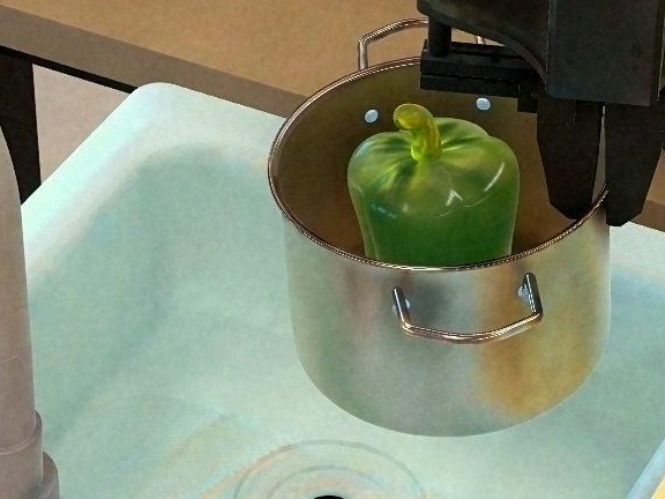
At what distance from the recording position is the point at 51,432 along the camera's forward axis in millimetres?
957

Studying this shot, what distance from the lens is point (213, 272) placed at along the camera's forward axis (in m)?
1.01

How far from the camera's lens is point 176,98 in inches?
39.54

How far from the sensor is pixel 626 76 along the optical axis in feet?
2.45

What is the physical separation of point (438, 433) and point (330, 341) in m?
0.04

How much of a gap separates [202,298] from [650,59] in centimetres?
30.1

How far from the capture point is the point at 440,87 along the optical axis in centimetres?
79.8

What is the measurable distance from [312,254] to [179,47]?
415 mm

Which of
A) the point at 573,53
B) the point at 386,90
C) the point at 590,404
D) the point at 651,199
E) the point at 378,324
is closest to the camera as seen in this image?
the point at 573,53

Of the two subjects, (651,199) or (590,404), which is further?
(651,199)

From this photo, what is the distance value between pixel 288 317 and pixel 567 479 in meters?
0.12

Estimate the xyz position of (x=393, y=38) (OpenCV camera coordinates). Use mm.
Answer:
(25, -86, 1216)

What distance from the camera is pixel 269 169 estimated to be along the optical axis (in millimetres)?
821

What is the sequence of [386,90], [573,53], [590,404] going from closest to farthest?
[573,53], [386,90], [590,404]

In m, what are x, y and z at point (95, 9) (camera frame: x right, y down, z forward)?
(-0.098, -0.099, 1.231)

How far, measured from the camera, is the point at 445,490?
94.1cm

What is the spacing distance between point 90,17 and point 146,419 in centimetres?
30.3

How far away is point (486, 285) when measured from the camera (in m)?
0.79

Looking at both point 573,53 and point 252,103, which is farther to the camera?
point 252,103

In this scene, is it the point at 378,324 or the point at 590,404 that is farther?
the point at 590,404

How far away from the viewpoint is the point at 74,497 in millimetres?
938

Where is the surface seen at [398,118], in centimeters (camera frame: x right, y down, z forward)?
(1.8, -3.6, 81.8)

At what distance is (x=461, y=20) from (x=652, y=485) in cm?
16.2
